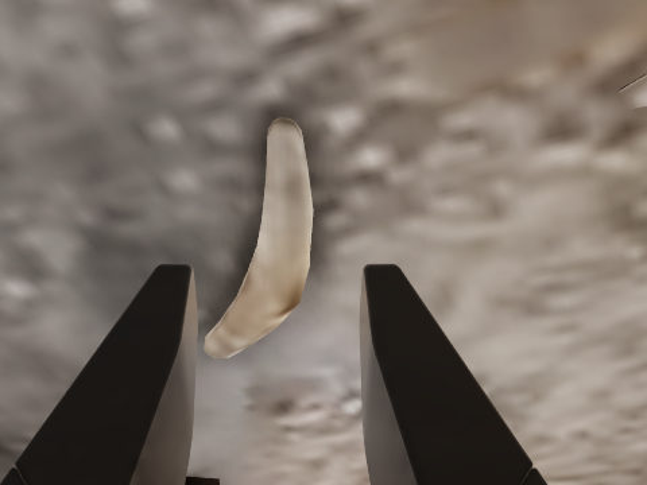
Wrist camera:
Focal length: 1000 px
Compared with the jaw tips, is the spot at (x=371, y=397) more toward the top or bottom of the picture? The spot at (x=371, y=397) is closer to the bottom edge than the jaw tips.
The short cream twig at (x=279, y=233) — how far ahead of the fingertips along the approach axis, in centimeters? 1.1 centimeters in the pointing direction.
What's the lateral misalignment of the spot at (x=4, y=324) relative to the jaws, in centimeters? Just about 4.3 centimeters to the left.
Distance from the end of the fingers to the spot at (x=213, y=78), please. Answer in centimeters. About 2.7 centimeters.
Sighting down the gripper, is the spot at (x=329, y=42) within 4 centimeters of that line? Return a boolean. True
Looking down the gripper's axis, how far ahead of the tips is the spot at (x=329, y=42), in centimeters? 1.4 centimeters ahead.
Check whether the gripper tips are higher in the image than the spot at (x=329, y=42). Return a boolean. False.
